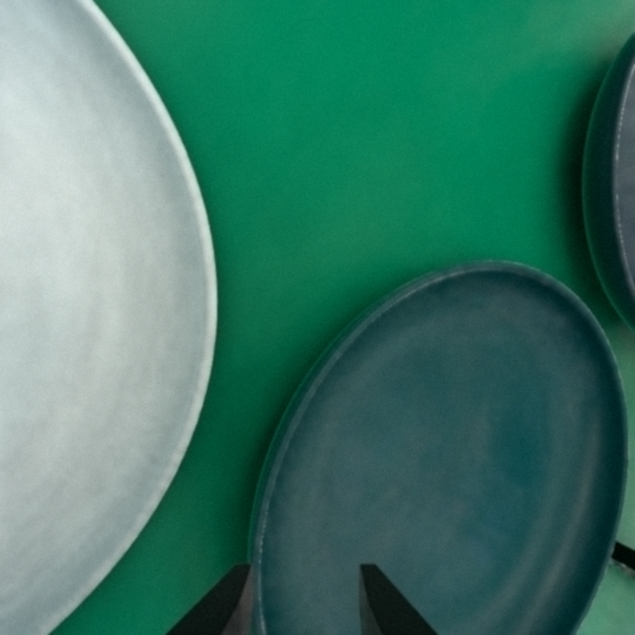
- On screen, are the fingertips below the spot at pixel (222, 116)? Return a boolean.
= True
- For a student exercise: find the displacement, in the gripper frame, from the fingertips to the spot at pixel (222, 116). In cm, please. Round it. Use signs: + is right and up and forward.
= (-3, 12, 6)
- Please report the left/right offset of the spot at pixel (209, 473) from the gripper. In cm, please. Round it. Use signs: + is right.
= -4
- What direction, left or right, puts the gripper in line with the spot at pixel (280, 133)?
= left
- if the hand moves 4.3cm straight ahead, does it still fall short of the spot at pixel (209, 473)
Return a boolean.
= True
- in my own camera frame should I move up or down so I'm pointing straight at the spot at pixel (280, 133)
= up
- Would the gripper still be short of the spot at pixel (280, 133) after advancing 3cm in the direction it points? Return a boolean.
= True
